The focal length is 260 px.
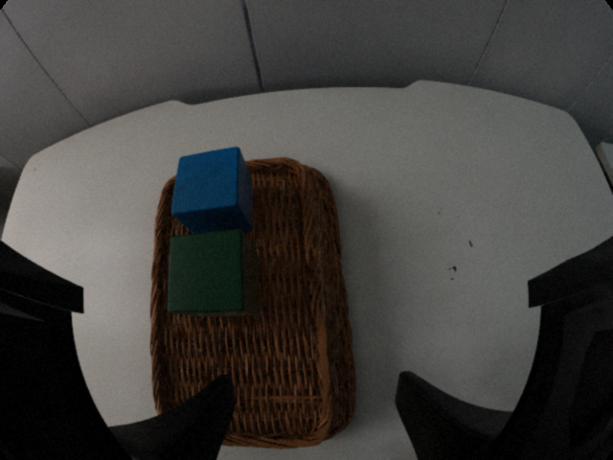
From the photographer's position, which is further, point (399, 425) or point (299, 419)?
point (399, 425)

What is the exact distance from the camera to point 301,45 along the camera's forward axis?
336mm

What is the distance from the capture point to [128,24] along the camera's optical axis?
0.235 m

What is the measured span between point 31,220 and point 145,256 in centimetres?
34.7

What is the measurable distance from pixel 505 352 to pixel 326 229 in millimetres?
258

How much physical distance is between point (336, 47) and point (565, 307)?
0.446 metres

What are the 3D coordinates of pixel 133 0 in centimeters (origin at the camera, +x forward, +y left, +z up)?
(20.2, 24.2, 32.1)

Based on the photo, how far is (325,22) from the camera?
298 millimetres

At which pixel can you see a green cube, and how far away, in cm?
[196, 281], 14.1 cm

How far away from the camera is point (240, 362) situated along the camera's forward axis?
0.575 feet

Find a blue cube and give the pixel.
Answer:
(216, 173)

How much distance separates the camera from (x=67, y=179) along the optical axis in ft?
1.068

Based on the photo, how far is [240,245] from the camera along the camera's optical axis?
0.489 feet

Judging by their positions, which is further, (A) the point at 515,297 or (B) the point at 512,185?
(B) the point at 512,185

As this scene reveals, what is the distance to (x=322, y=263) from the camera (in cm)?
21.9

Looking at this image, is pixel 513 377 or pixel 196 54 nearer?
pixel 513 377

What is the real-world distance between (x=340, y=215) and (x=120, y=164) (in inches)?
13.49

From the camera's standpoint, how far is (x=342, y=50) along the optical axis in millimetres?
348

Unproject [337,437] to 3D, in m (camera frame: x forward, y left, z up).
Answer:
(0.199, -0.031, -0.205)
